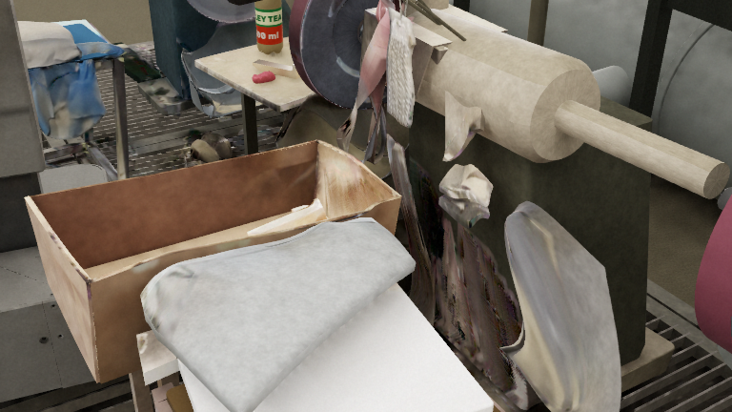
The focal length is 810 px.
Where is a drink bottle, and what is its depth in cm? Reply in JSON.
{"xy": [273, 10], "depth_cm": 195.1}
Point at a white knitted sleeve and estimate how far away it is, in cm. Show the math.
Location: (402, 56)
Endpoints: (398, 122), (402, 15)
Size in the image = sqrt((402 - 398)**2 + (122 - 15)**2) = 107 px
True size ~ 17.9 cm
Distance from the camera = focal length * true size / size in the image = 810 * 17.9 / 107 = 135.5 cm
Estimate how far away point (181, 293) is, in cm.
88.5
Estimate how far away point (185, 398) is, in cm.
87.8
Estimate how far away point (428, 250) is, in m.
1.548
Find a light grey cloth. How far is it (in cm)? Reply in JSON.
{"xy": [205, 319], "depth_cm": 84.7}
